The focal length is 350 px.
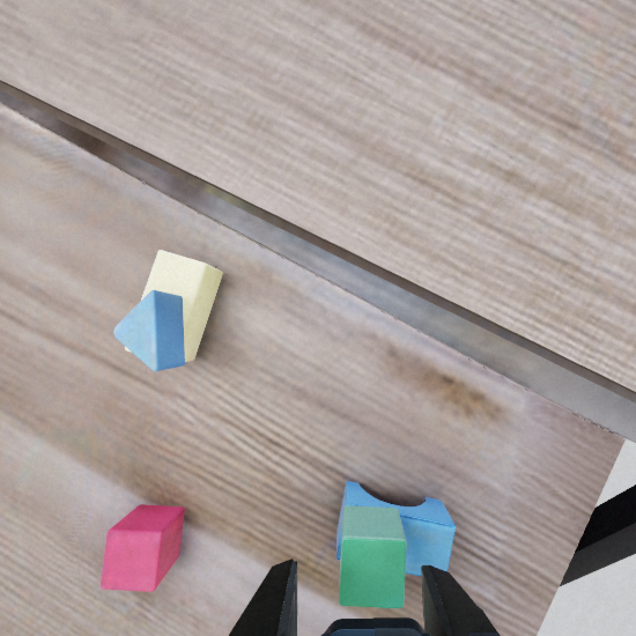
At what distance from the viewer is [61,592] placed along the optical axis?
236 mm

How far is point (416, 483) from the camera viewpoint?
0.721ft

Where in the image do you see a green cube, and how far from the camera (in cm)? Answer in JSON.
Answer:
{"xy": [378, 530], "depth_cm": 16.9}

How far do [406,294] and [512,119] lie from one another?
0.424 ft

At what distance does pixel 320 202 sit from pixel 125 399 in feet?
0.666

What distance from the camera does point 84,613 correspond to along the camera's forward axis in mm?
235

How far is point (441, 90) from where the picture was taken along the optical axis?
0.094 m

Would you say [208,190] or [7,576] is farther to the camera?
[7,576]

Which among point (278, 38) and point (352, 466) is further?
point (352, 466)

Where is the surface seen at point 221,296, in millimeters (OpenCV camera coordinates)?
(-61, -15, 234)

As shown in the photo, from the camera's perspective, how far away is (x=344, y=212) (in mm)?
95

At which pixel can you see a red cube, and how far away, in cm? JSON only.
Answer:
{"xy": [127, 566], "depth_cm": 20.3}

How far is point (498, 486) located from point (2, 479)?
0.307 metres

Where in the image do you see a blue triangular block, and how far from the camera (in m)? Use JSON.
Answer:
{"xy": [156, 340], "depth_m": 0.175}

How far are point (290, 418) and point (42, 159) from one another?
0.239 metres

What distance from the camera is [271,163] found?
9.8 centimetres

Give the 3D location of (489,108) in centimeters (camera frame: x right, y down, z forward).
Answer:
(4.9, -6.0, 9.3)

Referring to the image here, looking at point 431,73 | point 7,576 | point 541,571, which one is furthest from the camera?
point 7,576

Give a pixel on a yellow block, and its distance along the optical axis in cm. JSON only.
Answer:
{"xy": [199, 286], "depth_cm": 20.5}

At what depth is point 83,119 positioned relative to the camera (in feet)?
0.336

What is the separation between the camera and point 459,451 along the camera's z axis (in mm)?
218
